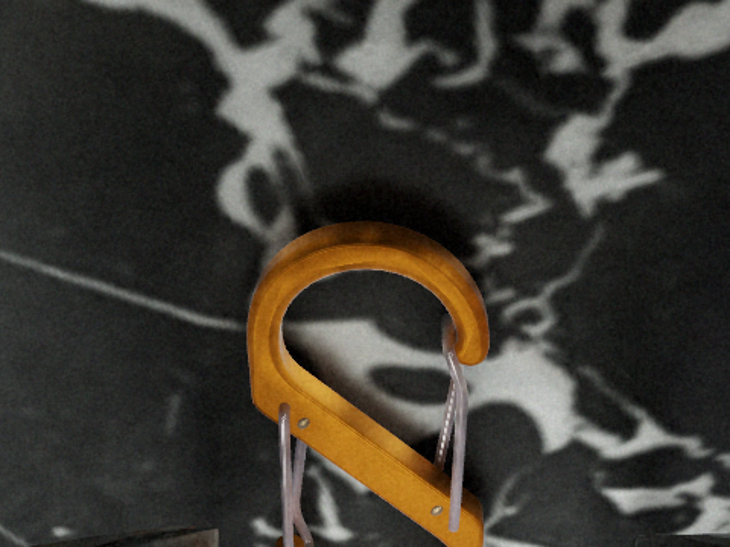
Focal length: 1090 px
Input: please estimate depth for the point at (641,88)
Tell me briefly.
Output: Estimated at 9.3 centimeters.
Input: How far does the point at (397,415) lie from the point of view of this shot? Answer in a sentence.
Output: That's 11.2 centimeters.
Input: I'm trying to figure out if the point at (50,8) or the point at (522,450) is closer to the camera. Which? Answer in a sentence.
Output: The closer one is the point at (50,8).
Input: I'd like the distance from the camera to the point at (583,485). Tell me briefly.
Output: Estimated at 11.6 centimeters.
